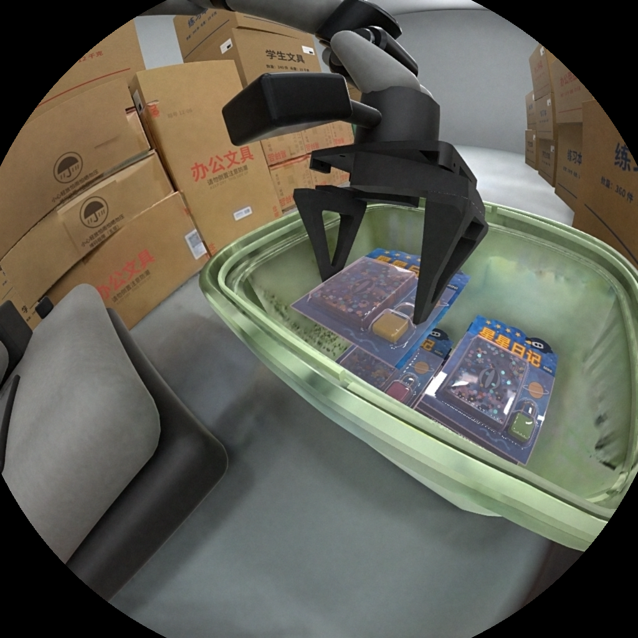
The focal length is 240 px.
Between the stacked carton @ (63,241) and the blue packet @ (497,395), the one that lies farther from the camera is the stacked carton.
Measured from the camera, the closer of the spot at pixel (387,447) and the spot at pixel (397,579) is the spot at pixel (387,447).
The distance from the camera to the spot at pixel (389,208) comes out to 250 mm.
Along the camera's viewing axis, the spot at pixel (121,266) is 458 mm out.
